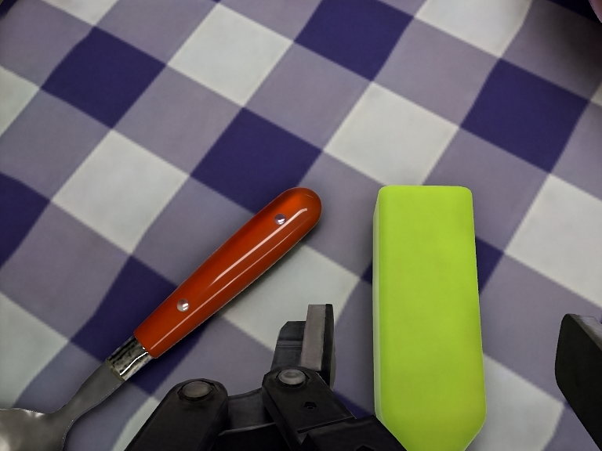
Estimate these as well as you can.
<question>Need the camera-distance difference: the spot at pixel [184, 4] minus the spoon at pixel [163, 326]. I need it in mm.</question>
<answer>Approximately 60 millimetres.</answer>
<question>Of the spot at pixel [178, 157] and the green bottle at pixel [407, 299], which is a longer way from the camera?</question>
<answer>The spot at pixel [178, 157] is more distant.</answer>
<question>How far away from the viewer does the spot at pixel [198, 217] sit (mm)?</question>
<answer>The depth is 241 millimetres.</answer>
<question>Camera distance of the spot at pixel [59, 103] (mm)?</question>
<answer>That's 262 millimetres.</answer>
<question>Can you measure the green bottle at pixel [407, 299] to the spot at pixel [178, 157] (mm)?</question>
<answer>120 millimetres</answer>
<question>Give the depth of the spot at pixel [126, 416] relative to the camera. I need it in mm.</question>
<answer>216 millimetres, roughly.</answer>
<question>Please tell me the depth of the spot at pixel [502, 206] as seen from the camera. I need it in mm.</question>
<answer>It's 236 millimetres away.</answer>
